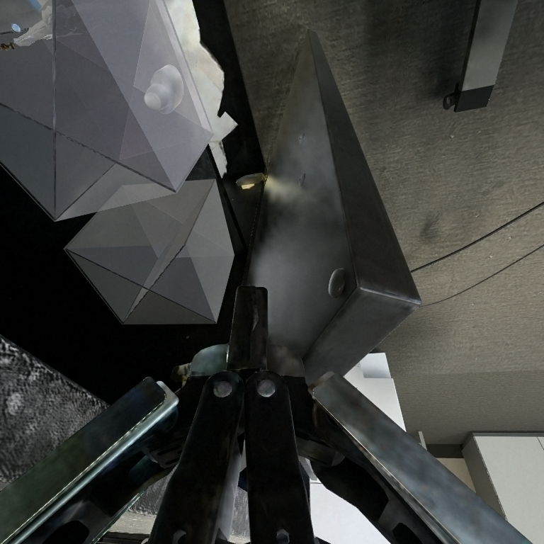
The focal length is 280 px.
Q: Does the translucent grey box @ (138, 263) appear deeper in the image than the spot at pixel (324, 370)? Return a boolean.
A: True
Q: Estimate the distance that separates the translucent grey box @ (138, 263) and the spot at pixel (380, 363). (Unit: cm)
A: 145.5
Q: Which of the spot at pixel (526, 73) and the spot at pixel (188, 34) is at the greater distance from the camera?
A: spot at pixel (526, 73)
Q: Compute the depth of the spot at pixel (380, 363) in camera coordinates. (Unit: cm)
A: 151.8
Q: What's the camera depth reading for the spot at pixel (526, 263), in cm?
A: 111.9
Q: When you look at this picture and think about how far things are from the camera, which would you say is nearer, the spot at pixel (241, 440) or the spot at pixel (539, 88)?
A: spot at pixel (241, 440)
